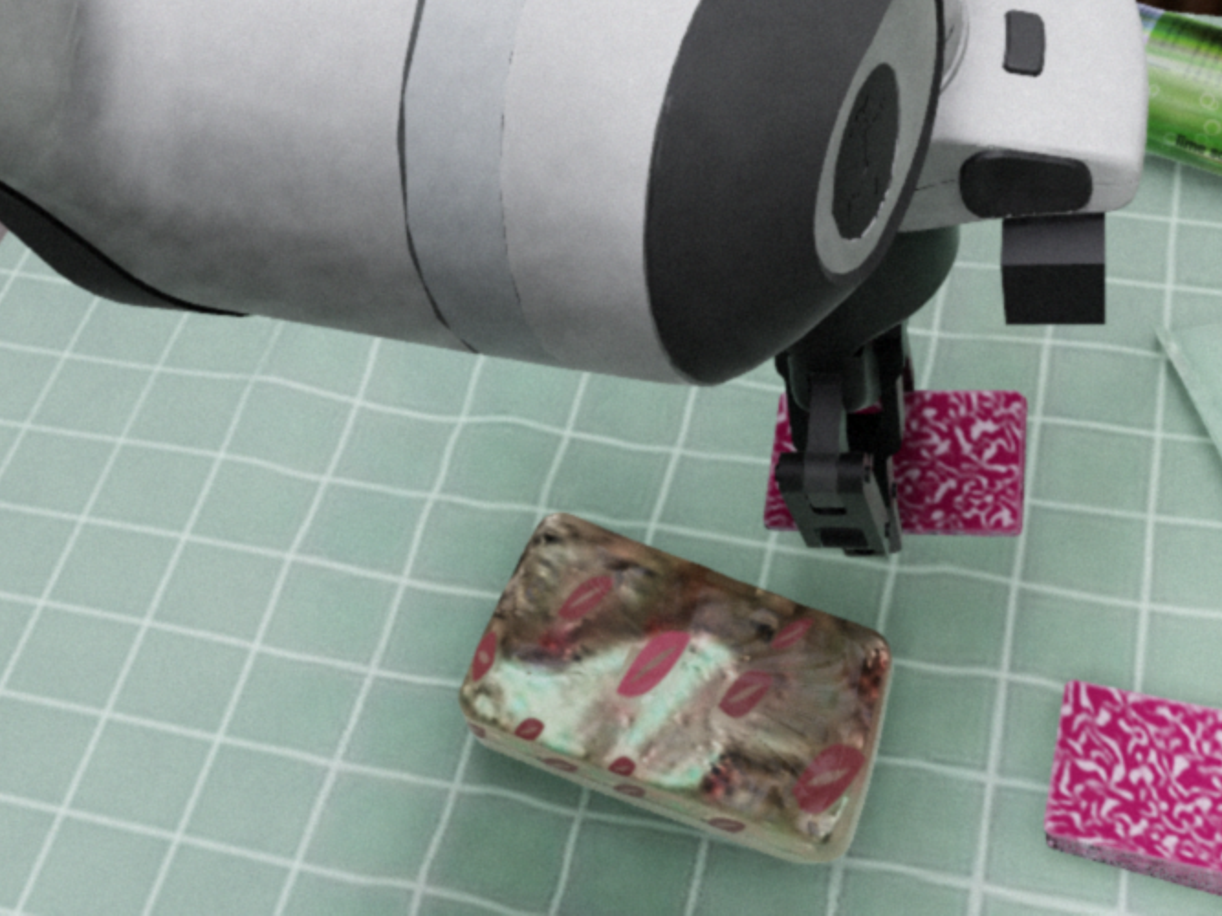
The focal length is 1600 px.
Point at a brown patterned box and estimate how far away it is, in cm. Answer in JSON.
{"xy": [563, 689], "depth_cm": 56.8}
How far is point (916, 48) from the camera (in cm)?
30.4
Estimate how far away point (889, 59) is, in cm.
28.8
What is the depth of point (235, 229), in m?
0.29
